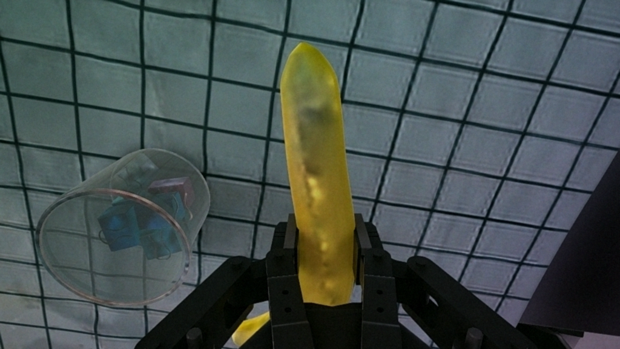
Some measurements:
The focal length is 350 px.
The surface at x=18, y=203 and the yellow banana at pixel x=328, y=263 are 274 mm apart.
Comparing how far the yellow banana at pixel x=328, y=263 and the surface at x=614, y=271 are from the camera, the nearer is the yellow banana at pixel x=328, y=263.
Measured from the camera, the surface at x=6, y=156 is 276 mm away.
Measured point to point, the surface at x=298, y=334 and the surface at x=614, y=271 are 764 mm apart.
The estimated distance from the surface at x=238, y=71 to the surface at x=193, y=74 is 32 mm.
Of the surface at x=193, y=74 and the surface at x=476, y=345, the one sitting further away is the surface at x=193, y=74.
